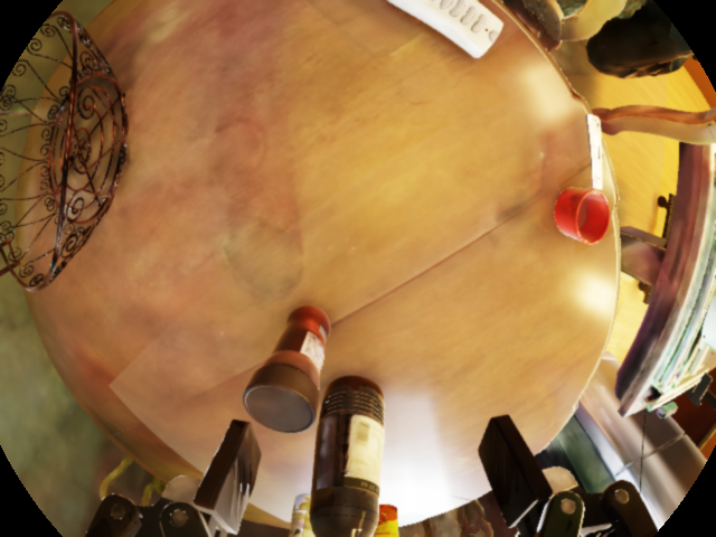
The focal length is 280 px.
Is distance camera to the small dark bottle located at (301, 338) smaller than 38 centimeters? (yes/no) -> Yes
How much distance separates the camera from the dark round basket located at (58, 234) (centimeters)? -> 12.2 centimeters
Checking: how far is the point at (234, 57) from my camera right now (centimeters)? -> 18.2 centimeters
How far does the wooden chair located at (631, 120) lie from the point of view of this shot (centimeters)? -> 19.9 centimeters
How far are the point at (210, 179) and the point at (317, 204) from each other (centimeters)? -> 10.6 centimeters
